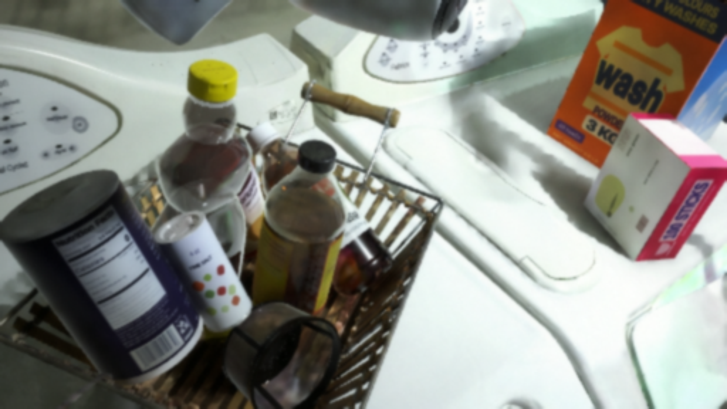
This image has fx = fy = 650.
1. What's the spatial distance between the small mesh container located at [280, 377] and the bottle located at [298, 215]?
0.152 m.
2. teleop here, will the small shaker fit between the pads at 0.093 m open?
Yes.
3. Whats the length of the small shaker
0.098 m.
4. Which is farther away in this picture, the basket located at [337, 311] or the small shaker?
The basket.
